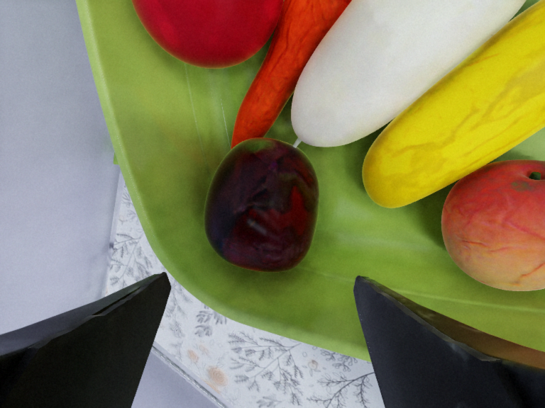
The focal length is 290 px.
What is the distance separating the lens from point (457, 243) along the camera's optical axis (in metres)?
0.144

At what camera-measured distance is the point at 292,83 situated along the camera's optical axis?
6.88 inches

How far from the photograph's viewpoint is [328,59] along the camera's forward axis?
0.443 ft

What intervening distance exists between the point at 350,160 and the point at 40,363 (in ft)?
0.593

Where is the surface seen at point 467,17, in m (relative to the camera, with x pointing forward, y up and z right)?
(0.109, 0.070, 0.073)

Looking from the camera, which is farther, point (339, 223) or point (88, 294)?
point (88, 294)

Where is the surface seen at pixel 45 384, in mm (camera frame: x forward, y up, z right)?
(64, -40, -50)

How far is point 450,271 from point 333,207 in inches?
3.29

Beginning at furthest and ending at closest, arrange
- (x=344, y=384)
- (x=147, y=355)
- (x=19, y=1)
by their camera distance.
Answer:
(x=344, y=384) → (x=19, y=1) → (x=147, y=355)

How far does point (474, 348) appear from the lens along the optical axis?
2.52 inches

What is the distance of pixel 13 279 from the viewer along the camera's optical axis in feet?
0.914

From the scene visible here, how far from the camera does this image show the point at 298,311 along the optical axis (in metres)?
0.172

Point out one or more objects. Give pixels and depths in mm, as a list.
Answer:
- dark red rounded fruit (281, 193): 165 mm

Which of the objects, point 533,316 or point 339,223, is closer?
point 533,316

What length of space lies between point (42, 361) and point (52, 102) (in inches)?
8.87

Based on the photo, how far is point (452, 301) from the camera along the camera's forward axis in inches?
6.36

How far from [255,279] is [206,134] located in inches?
4.44

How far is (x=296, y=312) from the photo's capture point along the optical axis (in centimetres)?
17.1
